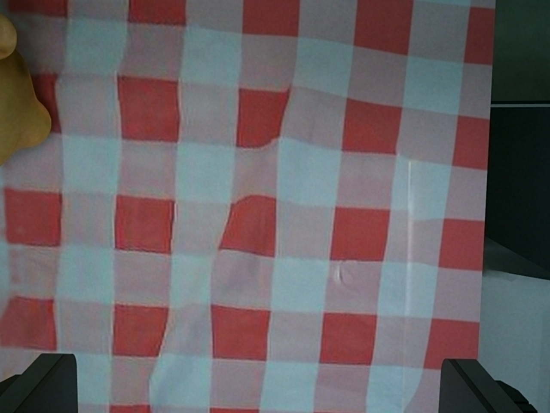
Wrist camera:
In this image, the depth of pixel column 365, row 124 is roughly 43.5 cm.
The z-distance from the camera to pixel column 172, row 334 is 45.5 cm.
From the lens, pixel column 168, row 94 is about 42.6 cm away.
The straight-line distance between pixel column 40, row 149 and pixel column 366, row 146 is 23.4 cm.
Seen from the camera, pixel column 260, row 172 lies at a depth of 43.7 cm.
The Euclidean distance from pixel column 365, row 124 to pixel column 172, row 334 measures 21.2 cm.
The distance between the camera and pixel column 366, row 146 comes out to 43.7 cm.
As far as I can tell, pixel column 40, row 149 is 42.9 cm from the camera.
